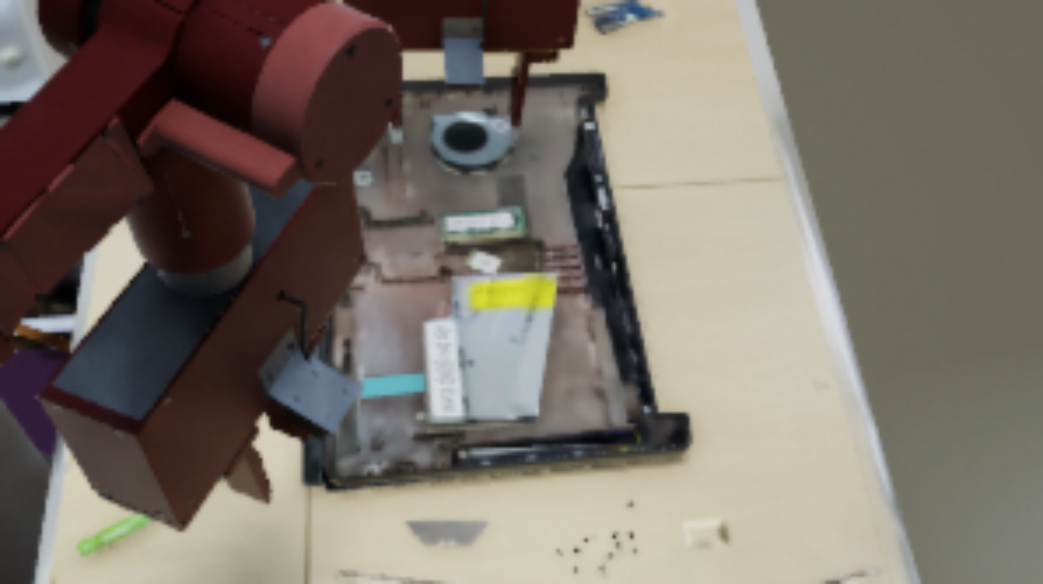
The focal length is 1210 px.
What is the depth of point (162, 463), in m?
0.474
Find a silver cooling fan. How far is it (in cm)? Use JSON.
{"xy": [460, 131], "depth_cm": 101.3}
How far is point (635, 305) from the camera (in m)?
0.928
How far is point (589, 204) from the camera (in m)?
0.975
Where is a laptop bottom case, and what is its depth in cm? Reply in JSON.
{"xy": [547, 155], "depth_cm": 101.3}
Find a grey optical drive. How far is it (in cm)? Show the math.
Location: (470, 351)
Opposite edges: (424, 353), (545, 353)
Size in pixels = 545 - 424 = 121 px
Real size ~ 8.7 cm
Distance = focal length * real size / size in pixels = 1210 * 8.7 / 121 = 87.0 cm
